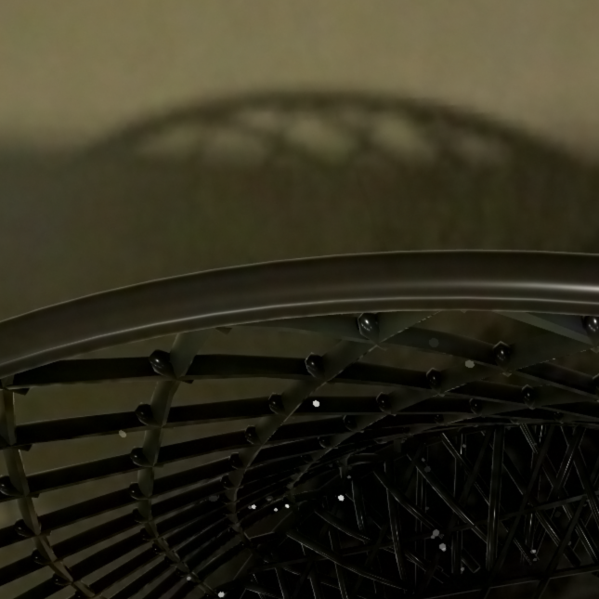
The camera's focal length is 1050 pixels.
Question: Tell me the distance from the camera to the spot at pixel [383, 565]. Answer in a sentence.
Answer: The distance from the camera to the spot at pixel [383, 565] is 16.6cm.

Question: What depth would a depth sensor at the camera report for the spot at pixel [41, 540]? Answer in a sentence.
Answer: Looking through the camera, the spot at pixel [41, 540] is about 9.2cm away.

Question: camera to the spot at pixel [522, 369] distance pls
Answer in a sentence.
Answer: From the lens, the spot at pixel [522, 369] is about 7.1cm away.

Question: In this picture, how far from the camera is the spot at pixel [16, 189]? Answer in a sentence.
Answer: From the viewpoint of this photo, the spot at pixel [16, 189] is 18.1cm away.

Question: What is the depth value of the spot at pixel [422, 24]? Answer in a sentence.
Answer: From where the picture was taken, the spot at pixel [422, 24] is about 16.3cm away.

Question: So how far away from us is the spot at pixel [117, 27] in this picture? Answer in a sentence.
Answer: The distance from the camera to the spot at pixel [117, 27] is 17.5cm.

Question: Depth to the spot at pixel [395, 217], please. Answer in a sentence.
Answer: The depth of the spot at pixel [395, 217] is 16.4cm.

